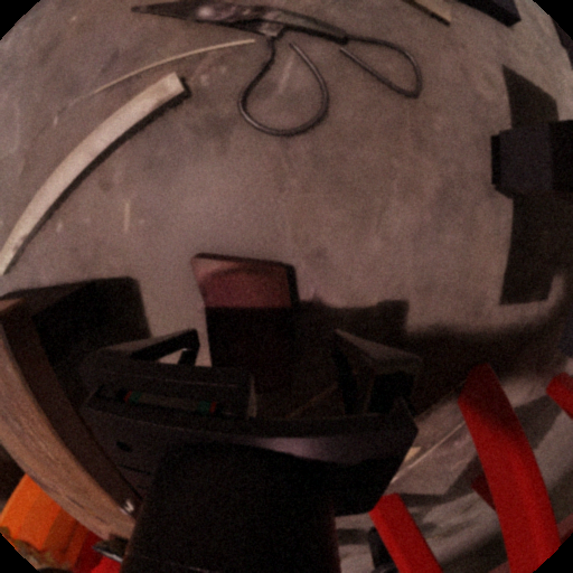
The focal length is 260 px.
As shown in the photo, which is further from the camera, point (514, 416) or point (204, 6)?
point (514, 416)

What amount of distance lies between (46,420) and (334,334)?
7.05 inches

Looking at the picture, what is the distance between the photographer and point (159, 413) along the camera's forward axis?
5.9cm

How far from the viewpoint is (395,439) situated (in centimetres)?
5.7

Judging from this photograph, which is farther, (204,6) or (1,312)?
(204,6)

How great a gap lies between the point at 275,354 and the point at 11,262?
26.9cm

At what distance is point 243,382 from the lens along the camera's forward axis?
74 millimetres

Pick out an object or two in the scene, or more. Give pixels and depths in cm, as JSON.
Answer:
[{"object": "red stool", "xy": [487, 409], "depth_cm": 16.5}, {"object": "dark metal shears", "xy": [200, 12], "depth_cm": 9.9}, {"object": "dark red block", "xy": [253, 291], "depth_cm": 15.5}, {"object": "pale flat strip", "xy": [44, 204], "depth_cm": 13.4}]

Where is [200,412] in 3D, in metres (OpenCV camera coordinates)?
(-0.023, 0.034, 0.062)

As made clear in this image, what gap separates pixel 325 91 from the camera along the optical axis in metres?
0.126

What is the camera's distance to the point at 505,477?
0.115 m

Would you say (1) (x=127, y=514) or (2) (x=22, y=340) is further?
(1) (x=127, y=514)

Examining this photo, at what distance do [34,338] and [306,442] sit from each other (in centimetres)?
14.5

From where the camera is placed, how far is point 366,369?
9.2cm

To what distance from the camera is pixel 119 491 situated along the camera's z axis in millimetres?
127

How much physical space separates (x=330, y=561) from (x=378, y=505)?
363 millimetres

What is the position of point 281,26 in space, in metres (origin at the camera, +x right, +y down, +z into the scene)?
(-0.003, -0.169, 0.109)

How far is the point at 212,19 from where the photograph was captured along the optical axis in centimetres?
10.2
